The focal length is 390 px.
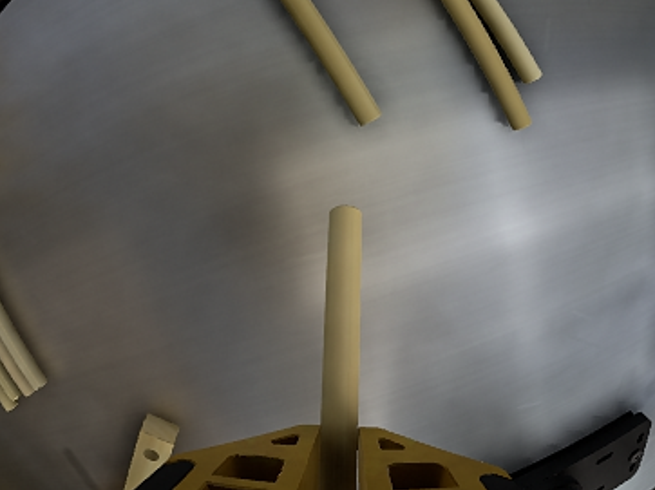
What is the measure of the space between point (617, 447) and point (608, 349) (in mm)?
79

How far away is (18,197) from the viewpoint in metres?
0.14

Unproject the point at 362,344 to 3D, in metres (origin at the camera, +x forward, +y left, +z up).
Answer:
(0.164, -0.015, -0.043)

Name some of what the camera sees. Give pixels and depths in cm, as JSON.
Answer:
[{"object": "light wooden dowel", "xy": [339, 348], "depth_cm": 9.1}]

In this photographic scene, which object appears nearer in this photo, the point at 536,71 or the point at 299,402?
the point at 536,71

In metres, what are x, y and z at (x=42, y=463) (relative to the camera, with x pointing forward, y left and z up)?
(0.170, 0.178, -0.129)

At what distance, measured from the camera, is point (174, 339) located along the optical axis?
0.16 metres

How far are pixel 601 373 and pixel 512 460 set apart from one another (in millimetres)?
76

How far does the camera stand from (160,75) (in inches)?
5.14

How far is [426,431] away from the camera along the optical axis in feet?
0.59

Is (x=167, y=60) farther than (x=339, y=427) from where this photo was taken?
Yes

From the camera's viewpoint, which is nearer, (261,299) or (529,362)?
(261,299)

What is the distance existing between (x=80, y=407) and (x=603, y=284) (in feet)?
0.92

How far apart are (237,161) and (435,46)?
0.09 meters

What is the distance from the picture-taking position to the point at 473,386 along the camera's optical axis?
0.18 metres

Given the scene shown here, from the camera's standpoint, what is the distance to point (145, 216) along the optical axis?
0.470 feet

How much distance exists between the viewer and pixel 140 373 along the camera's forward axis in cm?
15.9

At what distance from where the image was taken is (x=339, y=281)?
0.320 ft
